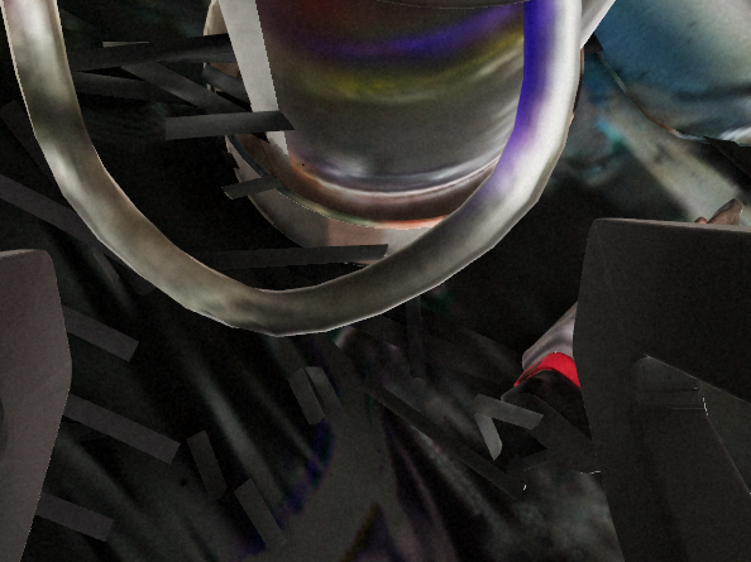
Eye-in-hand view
<question>Move the end effector until it points at the strip at (124, 424) — how far in each direction, sideways and vertical in centimeters? Use signs: + is right and down.</question>
<answer>[-7.5, 13.7]</answer>
<question>Estimate the vertical offset, in the gripper's frame, from the end-effector axis to pixel (153, 472). Measure in centimeters. Positive means down.</question>
<answer>16.5</answer>
<question>Move the jaws to point at pixel (175, 493): how far each way in centimeters? Use signs: + is right and down.</question>
<answer>[-6.2, 17.1]</answer>
<question>Looking at this frame, should the TCP go left to align with pixel (153, 472)? Write 1 for yes and 0 for no.</question>
<answer>1</answer>
<question>Estimate the camera's range to the strip at (124, 424). Measure in centimeters.</question>
<answer>27.5</answer>
<question>What's the forward offset of pixel (153, 472) from the fingertips along the tool axis in centimeters?</question>
<answer>16.2</answer>
<question>How much more forward travel do the fingers need to be level with pixel (175, 493) in centimeters?</question>
<answer>15.8</answer>
